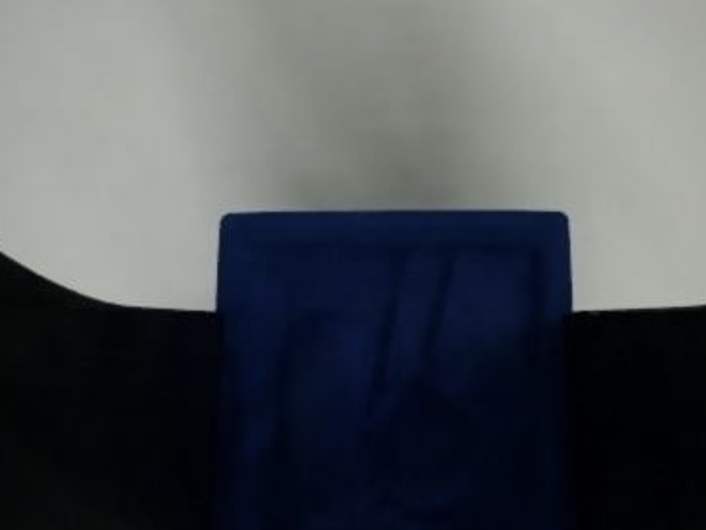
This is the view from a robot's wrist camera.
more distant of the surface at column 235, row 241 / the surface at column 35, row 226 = the surface at column 35, row 226
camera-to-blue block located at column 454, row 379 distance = 8.4 cm
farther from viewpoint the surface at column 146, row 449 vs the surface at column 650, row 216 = the surface at column 650, row 216
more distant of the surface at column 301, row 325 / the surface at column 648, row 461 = the surface at column 301, row 325
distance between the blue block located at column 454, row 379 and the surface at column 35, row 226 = 18.2 cm
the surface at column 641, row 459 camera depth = 6.5 cm
